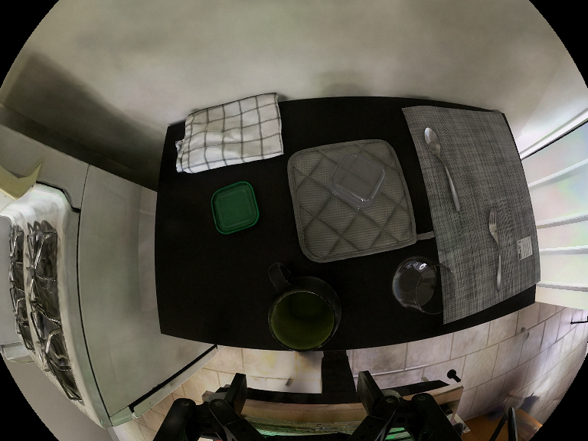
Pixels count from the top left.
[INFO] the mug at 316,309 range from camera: 35.6 centimeters
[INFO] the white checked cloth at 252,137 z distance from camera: 41.3 centimeters
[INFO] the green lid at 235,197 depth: 40.6 centimeters
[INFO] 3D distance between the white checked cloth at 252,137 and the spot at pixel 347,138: 18.7 centimeters
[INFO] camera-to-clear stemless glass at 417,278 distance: 25.2 centimeters
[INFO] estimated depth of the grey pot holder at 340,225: 36.8 centimeters
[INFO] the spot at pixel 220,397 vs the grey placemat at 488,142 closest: the spot at pixel 220,397
